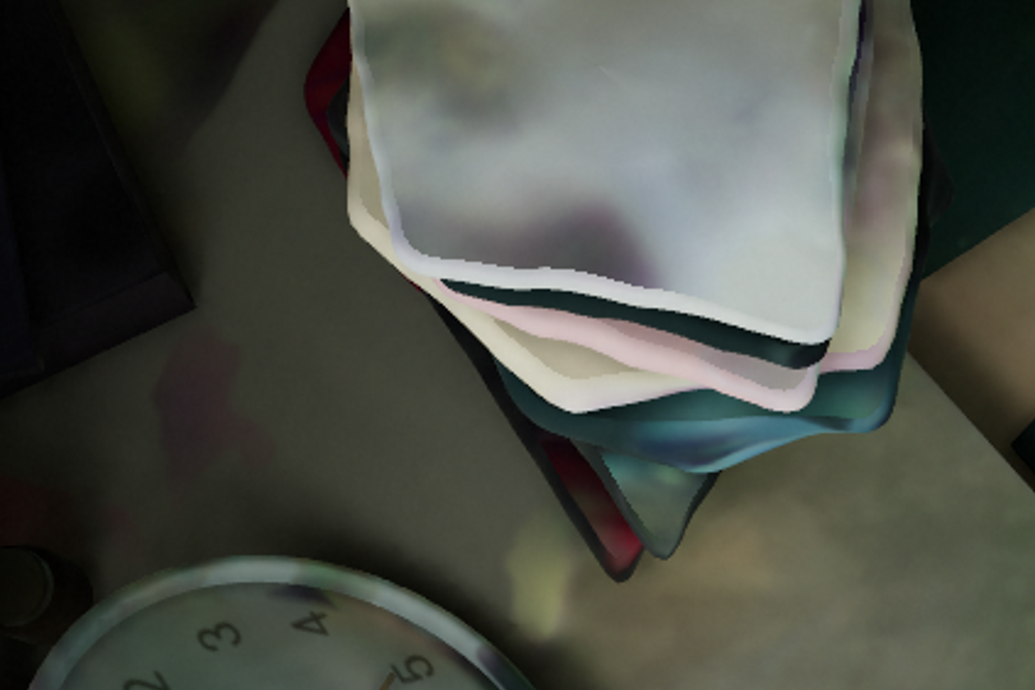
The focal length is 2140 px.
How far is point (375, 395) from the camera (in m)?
1.268
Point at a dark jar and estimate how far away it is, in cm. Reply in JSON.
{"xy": [11, 590], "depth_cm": 115.6}
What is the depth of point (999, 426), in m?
1.298
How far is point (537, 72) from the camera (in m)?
0.996
